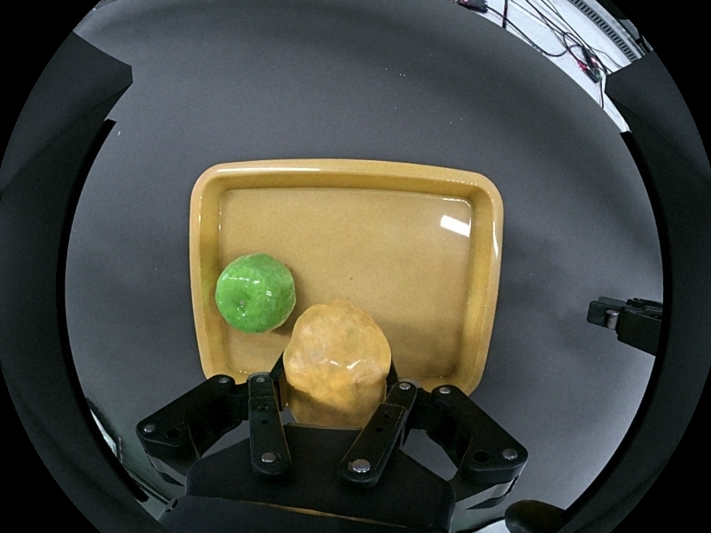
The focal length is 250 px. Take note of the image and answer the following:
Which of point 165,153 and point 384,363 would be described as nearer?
point 384,363

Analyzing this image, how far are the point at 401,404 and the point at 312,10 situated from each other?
452 millimetres

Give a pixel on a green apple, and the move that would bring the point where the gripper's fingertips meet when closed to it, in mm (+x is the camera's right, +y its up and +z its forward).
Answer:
(242, 291), offset (-82, 45, 38)

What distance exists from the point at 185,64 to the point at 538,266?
1.904 ft

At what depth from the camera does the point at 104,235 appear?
25.3 cm

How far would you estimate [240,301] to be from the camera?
0.199m

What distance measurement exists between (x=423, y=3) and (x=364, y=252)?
15.75 inches

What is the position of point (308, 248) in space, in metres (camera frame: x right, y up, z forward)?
(-0.049, 0.019, 0.262)

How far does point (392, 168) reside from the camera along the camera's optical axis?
227mm

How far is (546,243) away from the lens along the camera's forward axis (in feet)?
0.903

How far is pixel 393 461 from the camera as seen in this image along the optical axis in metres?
0.064

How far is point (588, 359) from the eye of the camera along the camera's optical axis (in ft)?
0.993

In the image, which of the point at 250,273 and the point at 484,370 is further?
the point at 484,370

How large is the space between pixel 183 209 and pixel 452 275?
1.077 ft

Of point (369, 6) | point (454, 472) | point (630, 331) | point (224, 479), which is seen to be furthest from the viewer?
point (454, 472)

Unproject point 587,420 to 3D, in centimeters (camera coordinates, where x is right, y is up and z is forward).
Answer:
(52.9, -35.0, 32.6)

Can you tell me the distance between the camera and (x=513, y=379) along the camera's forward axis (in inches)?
11.66

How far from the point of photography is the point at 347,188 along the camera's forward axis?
0.255 metres
